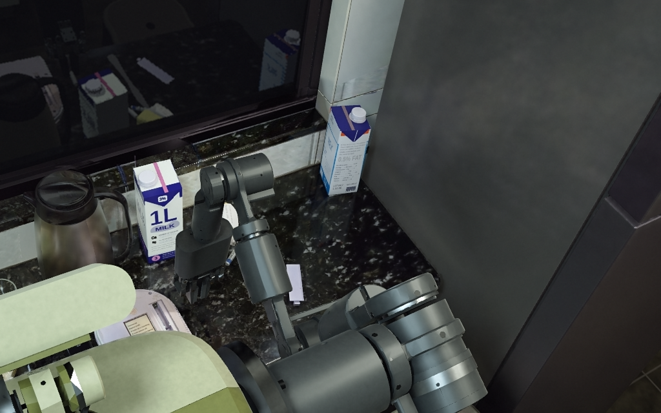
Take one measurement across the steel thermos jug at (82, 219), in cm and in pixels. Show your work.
Actual span ≈ 16.8 cm
Opposite edges: (34, 230), (129, 210)
Span in the image = √((129 - 34)² + (230 - 210)²) = 97 px
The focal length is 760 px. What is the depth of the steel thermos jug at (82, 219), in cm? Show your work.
Depth = focal length · actual span / span in the image = 760 · 16.8 / 97 = 131.6 cm
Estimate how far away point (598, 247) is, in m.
1.274
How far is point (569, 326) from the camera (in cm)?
140.0
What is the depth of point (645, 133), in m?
1.119
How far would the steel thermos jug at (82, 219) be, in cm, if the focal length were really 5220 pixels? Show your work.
Depth = focal length · actual span / span in the image = 5220 · 16.8 / 97 = 904.1 cm
